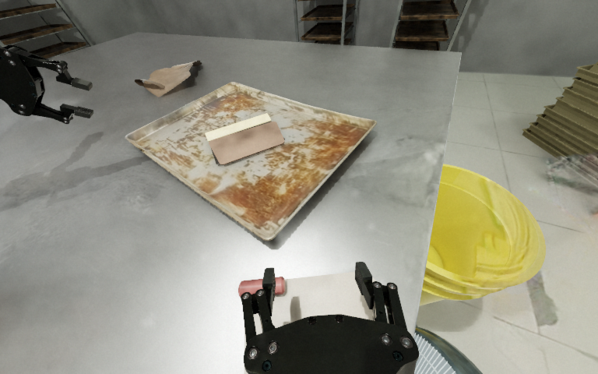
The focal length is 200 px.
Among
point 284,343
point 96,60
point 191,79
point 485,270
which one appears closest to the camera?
point 284,343

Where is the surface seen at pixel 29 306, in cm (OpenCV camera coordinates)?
(-33.9, 15.0, 24.7)

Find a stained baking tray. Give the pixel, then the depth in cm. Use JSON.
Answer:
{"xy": [270, 180], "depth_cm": 34.4}

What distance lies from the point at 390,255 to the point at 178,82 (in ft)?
2.494

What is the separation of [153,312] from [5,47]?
0.390 m

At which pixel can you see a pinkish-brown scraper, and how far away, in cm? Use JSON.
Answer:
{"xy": [239, 142], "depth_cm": 41.3}

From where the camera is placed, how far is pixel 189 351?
0.670 ft

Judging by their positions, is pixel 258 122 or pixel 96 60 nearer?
pixel 258 122

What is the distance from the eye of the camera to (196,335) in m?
0.213

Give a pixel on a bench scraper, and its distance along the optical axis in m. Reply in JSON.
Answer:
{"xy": [223, 132], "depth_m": 0.437}

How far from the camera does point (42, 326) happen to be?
0.231 m

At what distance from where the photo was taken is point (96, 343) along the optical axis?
0.216 meters

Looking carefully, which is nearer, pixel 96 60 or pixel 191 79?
pixel 191 79

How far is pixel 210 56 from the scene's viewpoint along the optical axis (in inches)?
33.55

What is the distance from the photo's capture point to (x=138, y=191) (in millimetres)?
362

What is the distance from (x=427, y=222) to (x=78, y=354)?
44.1 cm

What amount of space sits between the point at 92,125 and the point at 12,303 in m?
0.478

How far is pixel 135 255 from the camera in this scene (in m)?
0.280

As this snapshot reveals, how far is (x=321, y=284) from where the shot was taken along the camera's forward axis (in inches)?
9.11

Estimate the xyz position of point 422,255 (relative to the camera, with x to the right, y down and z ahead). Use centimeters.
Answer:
(15.4, 8.5, 24.6)
